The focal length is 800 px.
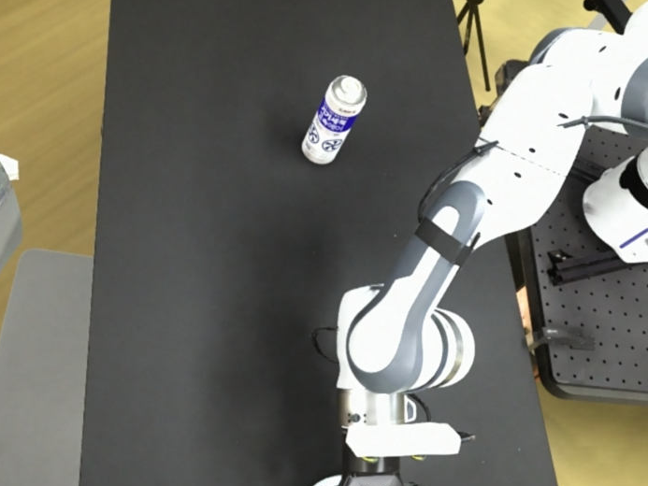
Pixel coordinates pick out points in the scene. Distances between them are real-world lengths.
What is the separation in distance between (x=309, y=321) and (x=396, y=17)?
69.2 centimetres

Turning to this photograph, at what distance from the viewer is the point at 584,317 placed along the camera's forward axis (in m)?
1.348

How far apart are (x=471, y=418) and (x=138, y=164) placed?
64.3 centimetres

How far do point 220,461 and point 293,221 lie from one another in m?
0.393

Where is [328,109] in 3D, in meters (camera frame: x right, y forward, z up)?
(0.007, 1.241, 0.208)

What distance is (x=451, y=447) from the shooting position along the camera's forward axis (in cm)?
96.6

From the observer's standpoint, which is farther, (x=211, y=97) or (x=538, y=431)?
(x=211, y=97)

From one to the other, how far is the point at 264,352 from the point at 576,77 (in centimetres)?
58.0

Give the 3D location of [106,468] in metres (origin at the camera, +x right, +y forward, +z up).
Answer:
(-0.278, 1.042, -0.288)

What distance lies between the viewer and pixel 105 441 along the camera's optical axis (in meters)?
1.057

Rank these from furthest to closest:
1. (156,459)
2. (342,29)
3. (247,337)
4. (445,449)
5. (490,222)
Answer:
(342,29)
(247,337)
(156,459)
(445,449)
(490,222)

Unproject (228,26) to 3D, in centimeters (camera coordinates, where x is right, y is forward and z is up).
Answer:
(-17.4, 144.0, 39.3)

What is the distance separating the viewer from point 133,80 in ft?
4.351

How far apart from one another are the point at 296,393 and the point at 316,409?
0.036 metres

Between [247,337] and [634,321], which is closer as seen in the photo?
[247,337]

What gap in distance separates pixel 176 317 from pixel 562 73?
626 mm

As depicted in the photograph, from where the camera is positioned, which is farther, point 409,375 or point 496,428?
point 496,428

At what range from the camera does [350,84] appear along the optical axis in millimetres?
1218

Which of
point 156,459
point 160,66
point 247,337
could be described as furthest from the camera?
point 160,66

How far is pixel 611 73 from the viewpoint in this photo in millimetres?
902

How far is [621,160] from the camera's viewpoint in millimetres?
1543

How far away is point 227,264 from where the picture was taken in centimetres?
122.2

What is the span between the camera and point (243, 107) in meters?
1.367
